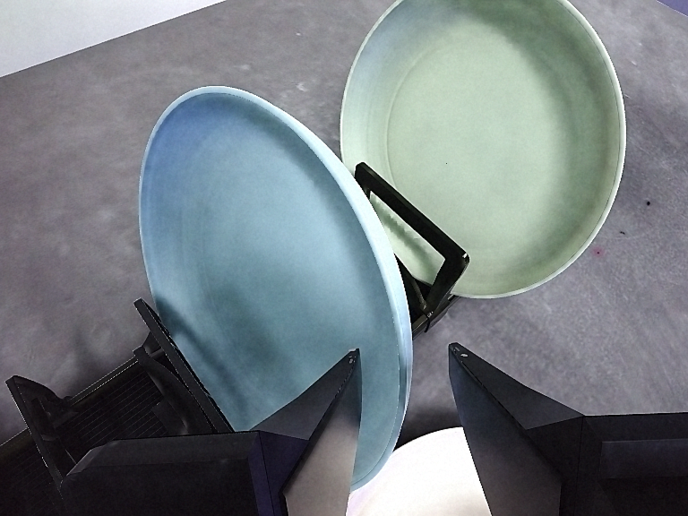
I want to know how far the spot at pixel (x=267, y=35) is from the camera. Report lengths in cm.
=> approximately 48.1 centimetres
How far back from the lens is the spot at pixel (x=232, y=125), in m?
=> approximately 0.195 metres
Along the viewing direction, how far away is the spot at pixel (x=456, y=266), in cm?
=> approximately 25.1 centimetres
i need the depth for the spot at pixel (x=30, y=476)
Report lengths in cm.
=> approximately 24.6 centimetres
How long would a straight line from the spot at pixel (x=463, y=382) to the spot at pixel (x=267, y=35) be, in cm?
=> approximately 49.2 centimetres
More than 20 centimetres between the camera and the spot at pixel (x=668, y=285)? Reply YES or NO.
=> YES
